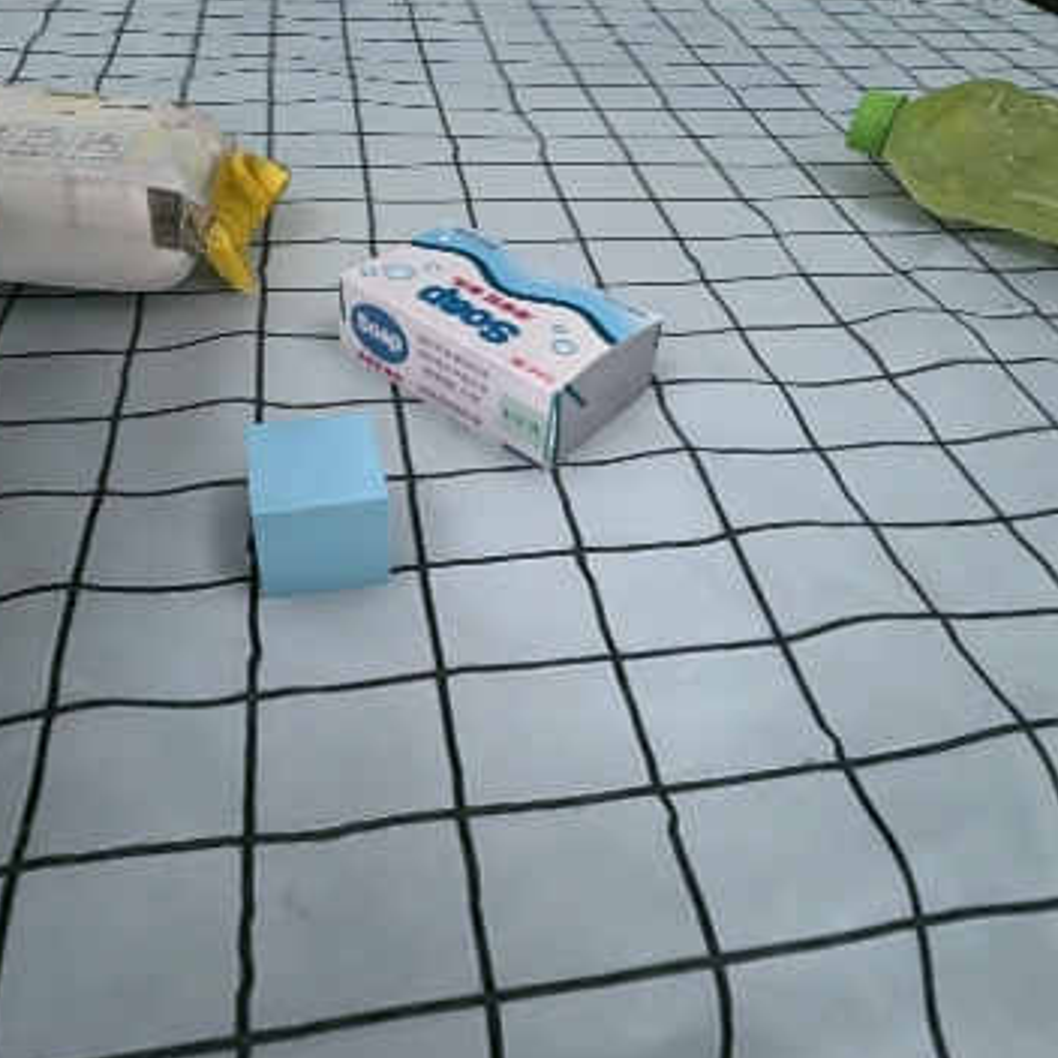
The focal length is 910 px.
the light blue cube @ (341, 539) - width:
35 mm
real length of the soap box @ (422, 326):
111 mm
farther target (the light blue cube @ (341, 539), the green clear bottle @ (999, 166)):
the green clear bottle
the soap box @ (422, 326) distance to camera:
305 mm
